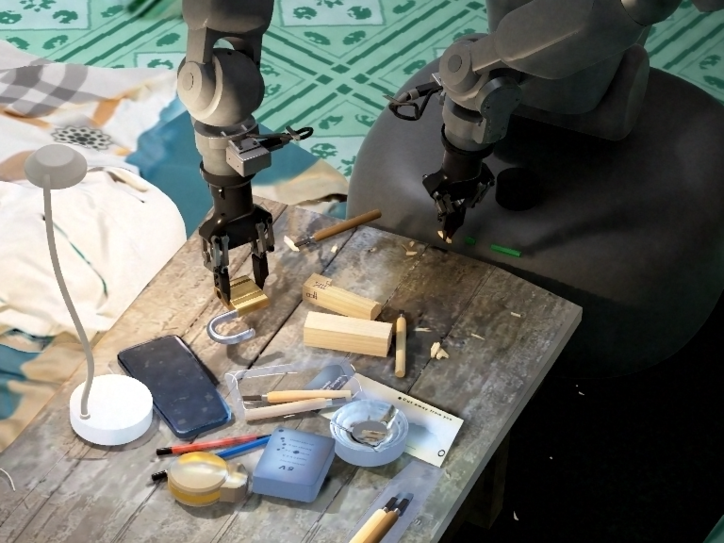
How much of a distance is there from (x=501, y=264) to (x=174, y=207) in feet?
1.899

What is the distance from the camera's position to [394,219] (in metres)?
3.291

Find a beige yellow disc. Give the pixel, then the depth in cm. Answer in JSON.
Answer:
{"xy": [202, 473], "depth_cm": 277.9}

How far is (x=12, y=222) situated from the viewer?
139.44 inches

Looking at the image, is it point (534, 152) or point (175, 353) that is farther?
point (534, 152)

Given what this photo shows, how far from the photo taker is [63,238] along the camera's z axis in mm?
3474

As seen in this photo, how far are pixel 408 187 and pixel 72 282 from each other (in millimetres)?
525

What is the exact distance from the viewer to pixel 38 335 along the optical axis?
11.204ft

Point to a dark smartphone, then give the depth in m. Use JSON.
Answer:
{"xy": [178, 408], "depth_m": 2.891}

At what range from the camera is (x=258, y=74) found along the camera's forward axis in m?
2.862

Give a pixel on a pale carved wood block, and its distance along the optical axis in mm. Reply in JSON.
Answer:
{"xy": [343, 303], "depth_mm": 3047}

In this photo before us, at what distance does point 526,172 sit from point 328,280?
36.9 cm

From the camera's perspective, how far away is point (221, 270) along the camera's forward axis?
295.9 centimetres

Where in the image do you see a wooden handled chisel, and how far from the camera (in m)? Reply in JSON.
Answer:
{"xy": [348, 226], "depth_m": 3.190}

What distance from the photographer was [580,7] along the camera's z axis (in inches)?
107.60

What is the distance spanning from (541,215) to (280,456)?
2.085 ft

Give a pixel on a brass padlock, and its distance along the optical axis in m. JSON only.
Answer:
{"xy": [249, 300], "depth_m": 2.996}

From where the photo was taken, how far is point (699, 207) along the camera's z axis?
10.818 feet

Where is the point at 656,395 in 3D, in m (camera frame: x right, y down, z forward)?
(0.417, 0.176, 3.357)

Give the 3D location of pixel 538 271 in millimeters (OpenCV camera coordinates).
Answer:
(240, 1, 3215)

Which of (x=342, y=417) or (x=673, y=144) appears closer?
(x=342, y=417)
